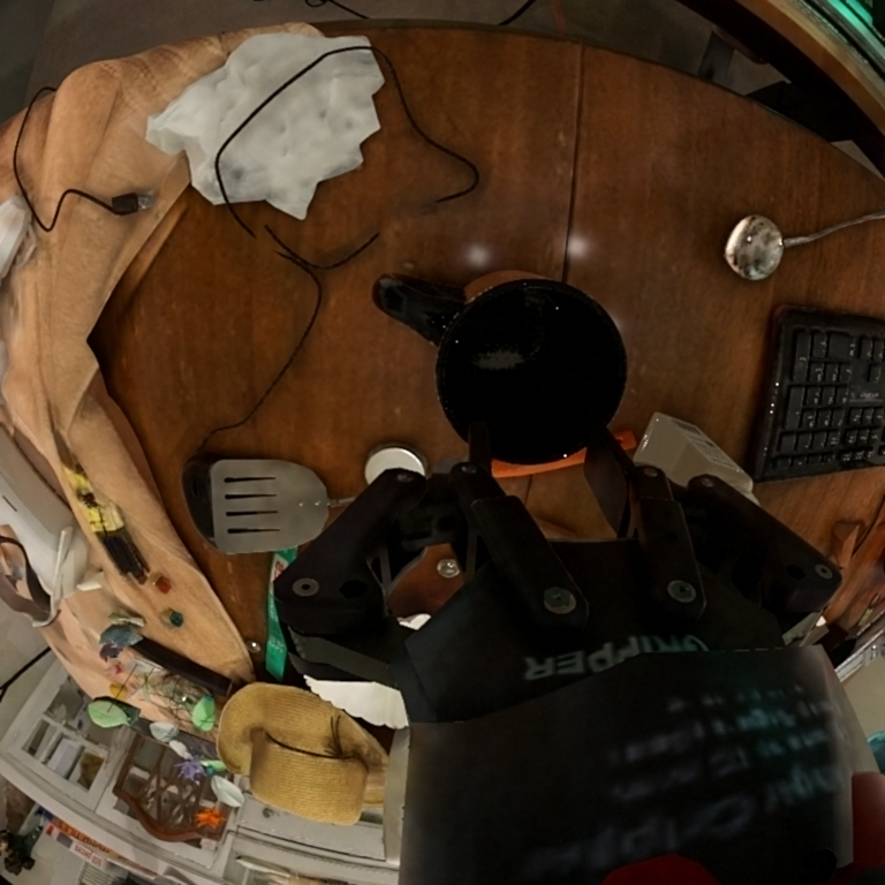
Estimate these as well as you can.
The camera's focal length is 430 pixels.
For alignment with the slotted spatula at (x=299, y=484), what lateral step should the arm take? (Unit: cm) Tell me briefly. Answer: It's 14.7 centimeters to the left.
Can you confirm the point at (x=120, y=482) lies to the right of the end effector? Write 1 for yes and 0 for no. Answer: 0
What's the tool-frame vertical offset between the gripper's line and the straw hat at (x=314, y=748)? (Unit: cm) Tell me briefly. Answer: Move 40.0 centimeters down.
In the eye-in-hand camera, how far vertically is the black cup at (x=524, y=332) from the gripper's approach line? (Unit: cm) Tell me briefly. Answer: Roughly 2.5 centimeters up.
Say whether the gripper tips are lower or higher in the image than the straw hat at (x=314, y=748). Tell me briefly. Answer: In the image, the gripper tips appear higher than the straw hat at (x=314, y=748).
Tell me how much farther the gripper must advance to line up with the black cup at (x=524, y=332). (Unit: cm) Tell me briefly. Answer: Around 10.8 centimeters forward.
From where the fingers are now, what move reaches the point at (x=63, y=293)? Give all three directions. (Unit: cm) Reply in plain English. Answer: 31.0 centimeters to the left, 7.9 centimeters up and 6.9 centimeters forward, relative to the hand.
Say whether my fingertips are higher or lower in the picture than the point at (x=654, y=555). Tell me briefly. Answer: In the picture, the fingertips appear higher than the point at (x=654, y=555).
